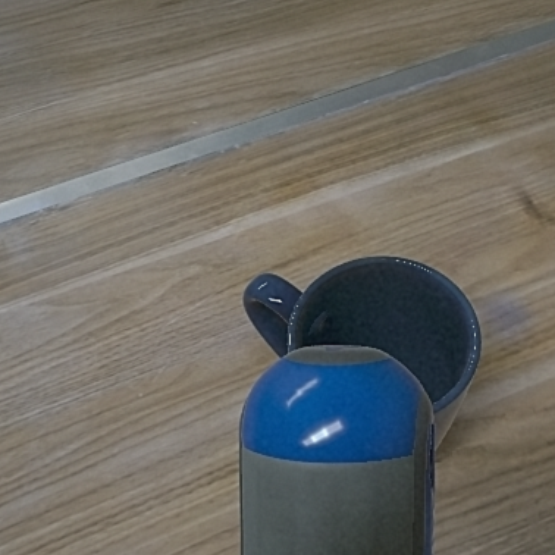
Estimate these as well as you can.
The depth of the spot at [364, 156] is 52.1 centimetres.
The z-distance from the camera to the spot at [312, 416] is 11.1 centimetres.
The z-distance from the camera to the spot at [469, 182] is 49.9 centimetres.
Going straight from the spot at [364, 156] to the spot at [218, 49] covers 16.6 centimetres.
